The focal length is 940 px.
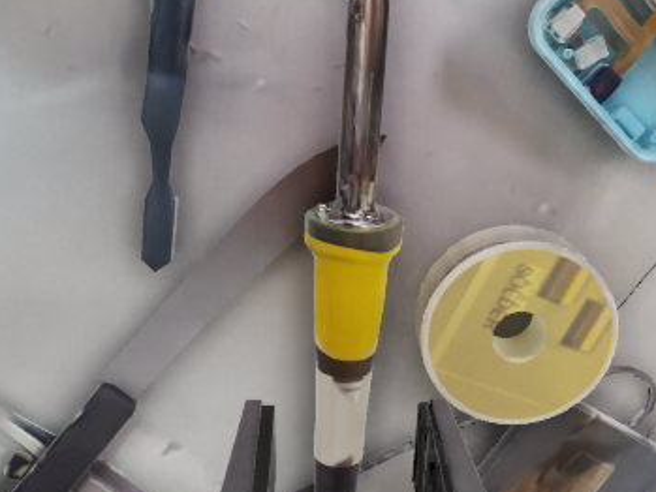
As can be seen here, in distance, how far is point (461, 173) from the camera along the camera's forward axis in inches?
12.29

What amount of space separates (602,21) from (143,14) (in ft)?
0.46

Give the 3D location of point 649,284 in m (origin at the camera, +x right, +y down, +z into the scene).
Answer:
(0.110, 0.013, 0.324)

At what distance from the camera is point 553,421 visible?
32.1 cm

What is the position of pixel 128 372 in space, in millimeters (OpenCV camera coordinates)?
(-69, 44, 323)

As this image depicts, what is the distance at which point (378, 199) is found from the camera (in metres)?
0.31

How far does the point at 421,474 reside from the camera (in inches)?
8.19

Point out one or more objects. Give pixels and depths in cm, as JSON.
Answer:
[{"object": "solder spool", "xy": [478, 284], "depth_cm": 30.0}]

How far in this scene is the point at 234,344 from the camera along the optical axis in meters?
0.33

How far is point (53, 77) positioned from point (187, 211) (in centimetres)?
5.9

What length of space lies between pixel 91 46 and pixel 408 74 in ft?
0.33

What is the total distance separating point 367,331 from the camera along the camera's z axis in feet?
0.99

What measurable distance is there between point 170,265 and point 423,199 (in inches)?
3.48

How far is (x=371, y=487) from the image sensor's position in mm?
346

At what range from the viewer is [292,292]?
0.32 metres
